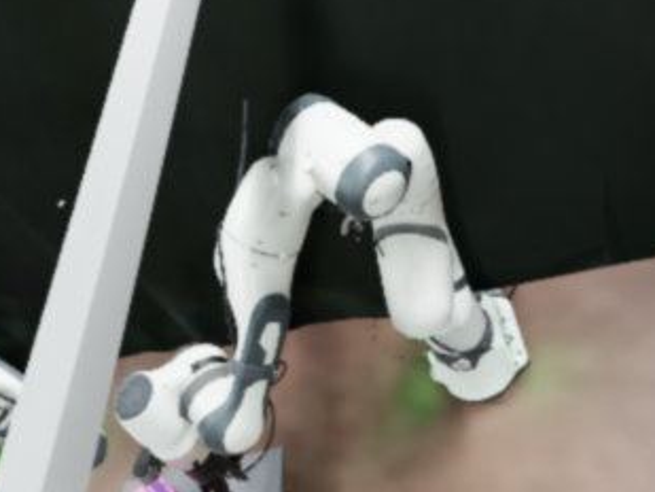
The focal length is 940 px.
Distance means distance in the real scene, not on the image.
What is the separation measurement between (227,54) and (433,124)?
0.359 metres

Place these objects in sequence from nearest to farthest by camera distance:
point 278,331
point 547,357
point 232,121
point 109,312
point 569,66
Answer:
point 109,312 → point 278,331 → point 569,66 → point 232,121 → point 547,357

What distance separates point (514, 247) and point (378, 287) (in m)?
0.280

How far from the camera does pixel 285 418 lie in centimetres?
192.1

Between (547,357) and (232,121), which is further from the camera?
(547,357)

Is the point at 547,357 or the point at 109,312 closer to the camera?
the point at 109,312

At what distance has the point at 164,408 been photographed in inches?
51.99

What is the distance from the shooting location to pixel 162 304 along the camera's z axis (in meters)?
2.056

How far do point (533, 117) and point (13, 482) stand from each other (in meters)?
1.278

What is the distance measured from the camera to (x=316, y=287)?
1936mm

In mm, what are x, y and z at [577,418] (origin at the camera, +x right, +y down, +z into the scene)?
(442, 305, 1650)

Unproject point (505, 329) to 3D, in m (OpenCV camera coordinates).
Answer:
(0.338, 0.159, 1.781)

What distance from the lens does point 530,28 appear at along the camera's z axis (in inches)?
56.27

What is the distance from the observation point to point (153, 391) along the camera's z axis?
1.309m

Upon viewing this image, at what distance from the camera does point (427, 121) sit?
5.182ft

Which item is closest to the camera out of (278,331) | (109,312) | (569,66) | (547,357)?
(109,312)

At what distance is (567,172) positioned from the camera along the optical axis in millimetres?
1647

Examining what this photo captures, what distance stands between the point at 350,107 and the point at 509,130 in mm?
269

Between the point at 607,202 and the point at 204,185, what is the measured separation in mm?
728

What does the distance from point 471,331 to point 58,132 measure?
0.810 metres

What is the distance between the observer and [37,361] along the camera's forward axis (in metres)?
0.461

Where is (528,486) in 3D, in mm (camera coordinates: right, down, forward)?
(349, 417, 1610)
